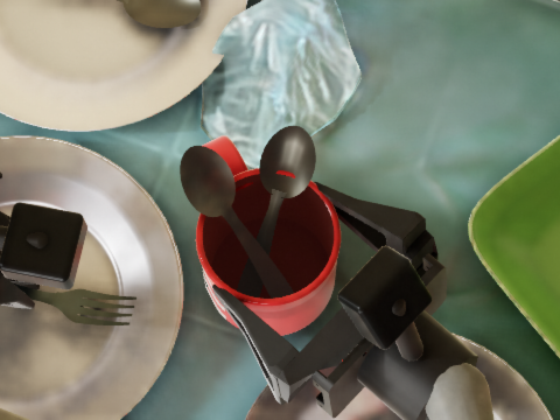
The metal spoon near x=211, y=188 — depth in m? Leave out the unit.
1.43
If you measured straight from the spot at x=419, y=35 to the metal fork near x=75, y=296 with a ruler, what would you get in m? Leave out the unit.
0.29
Please tell me the depth of the spot at x=481, y=86 as seen from the camera. Use m. Leave out the unit.
1.55
What depth does the camera see the metal fork near x=75, y=296 at in m? Leave out the unit.
1.49
Distance of the spot at x=359, y=296 from the lens in m? Leave out the unit.
1.30
